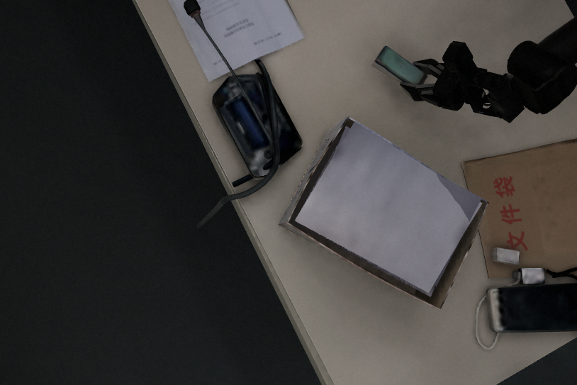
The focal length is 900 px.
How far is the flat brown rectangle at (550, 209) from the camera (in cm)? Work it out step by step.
Physical size ≈ 27.2 cm
Edges: (541, 146), (559, 272)
Size in the image = √((559 - 541)² + (272 - 146)²) = 127 px
Distance = focal length × physical size / size in the image = 900 × 27.2 / 127 = 192.8 cm
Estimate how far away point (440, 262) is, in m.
1.686
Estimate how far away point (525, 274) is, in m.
1.891
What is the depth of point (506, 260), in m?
1.875
